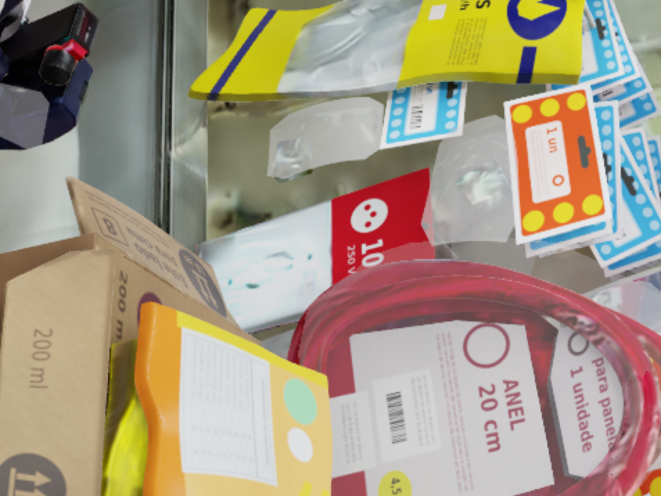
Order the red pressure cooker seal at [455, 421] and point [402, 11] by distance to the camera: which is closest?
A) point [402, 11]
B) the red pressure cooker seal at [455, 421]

B) the red pressure cooker seal at [455, 421]

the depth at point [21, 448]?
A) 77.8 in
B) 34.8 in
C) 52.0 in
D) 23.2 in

D) 23.2 in

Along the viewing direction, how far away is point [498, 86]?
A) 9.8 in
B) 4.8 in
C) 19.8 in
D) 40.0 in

D) 40.0 in

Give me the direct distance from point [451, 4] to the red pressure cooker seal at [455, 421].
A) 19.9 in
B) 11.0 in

B) 11.0 in

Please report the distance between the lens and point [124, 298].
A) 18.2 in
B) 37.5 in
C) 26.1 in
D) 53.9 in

C) 26.1 in

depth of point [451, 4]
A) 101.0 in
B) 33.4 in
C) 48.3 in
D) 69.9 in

B) 33.4 in

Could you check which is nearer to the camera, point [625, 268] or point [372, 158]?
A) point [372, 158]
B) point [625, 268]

B) point [625, 268]

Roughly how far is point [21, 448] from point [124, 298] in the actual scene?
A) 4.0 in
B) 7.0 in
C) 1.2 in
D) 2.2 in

A) 4.0 in

